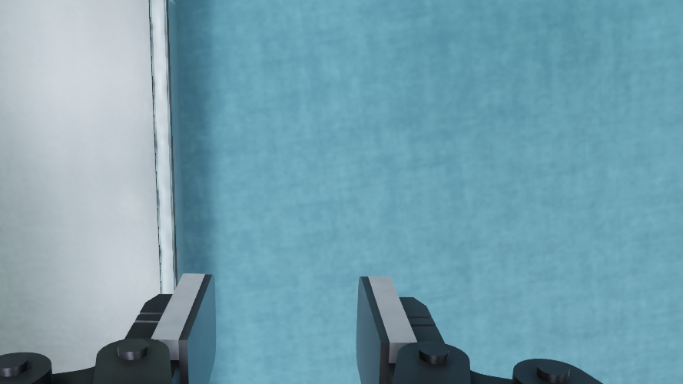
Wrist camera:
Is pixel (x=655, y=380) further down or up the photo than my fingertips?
down
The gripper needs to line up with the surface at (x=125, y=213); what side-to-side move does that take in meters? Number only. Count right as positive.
-0.060
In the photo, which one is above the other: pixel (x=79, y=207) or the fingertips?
pixel (x=79, y=207)
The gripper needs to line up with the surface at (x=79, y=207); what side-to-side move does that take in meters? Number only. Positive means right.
-0.076
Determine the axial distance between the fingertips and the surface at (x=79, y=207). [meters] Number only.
0.100
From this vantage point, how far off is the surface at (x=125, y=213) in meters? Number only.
0.256
